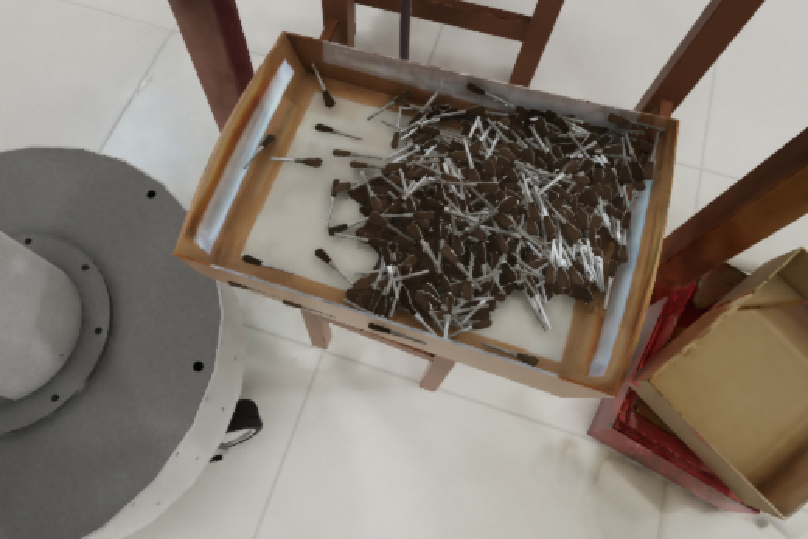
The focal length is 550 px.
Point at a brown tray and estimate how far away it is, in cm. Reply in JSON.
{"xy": [288, 95], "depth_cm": 49.7}
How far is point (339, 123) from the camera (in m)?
0.492
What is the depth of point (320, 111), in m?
0.497
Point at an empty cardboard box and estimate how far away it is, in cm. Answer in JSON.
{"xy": [755, 361], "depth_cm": 85.1}
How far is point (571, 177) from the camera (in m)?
0.432
